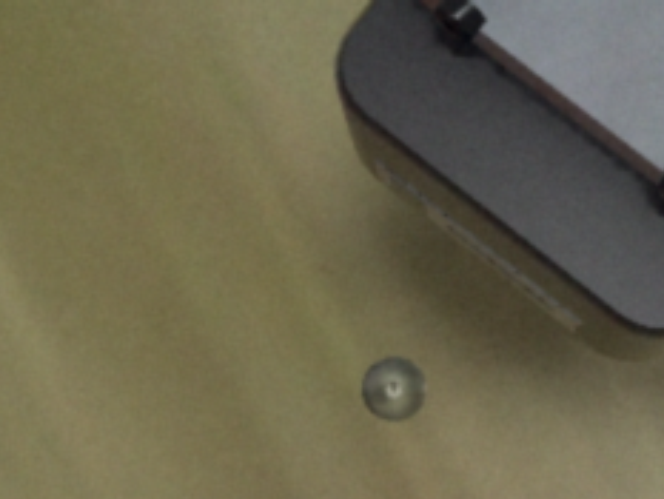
Before I do anything, I need to know how wide the silver thumbtack is. 0.010 metres.
